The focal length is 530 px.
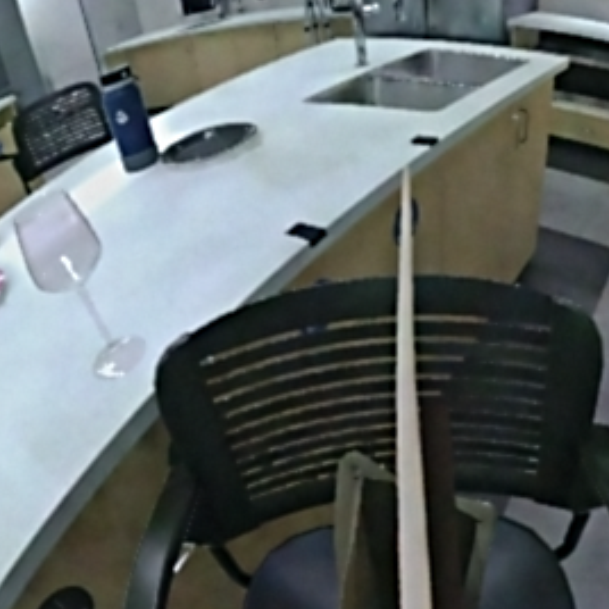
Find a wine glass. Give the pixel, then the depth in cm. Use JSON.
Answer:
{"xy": [60, 228], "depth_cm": 50.1}

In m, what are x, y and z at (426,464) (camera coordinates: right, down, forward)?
(0.023, 0.030, 0.094)

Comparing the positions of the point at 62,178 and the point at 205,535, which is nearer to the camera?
the point at 205,535

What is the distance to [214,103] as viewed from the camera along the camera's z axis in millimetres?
1530

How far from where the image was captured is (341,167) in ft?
3.117

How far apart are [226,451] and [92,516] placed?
0.183 meters

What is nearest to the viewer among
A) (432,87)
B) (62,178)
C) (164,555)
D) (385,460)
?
(164,555)

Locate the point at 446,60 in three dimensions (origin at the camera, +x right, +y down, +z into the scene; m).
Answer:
(0.451, -0.917, 1.757)

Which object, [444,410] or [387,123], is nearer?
[444,410]

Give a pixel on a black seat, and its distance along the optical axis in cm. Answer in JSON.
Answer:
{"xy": [307, 605], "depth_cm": 65.7}

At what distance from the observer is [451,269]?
1.306 m

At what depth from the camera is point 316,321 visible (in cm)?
51.1

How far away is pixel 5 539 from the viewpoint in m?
0.466

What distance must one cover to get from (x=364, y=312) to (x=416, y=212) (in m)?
0.613

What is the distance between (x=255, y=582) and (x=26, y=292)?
0.633 meters

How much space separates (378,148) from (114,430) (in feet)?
2.331

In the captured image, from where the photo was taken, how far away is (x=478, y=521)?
306 millimetres

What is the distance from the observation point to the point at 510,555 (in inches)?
25.00

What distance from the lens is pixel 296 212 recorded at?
2.741 ft
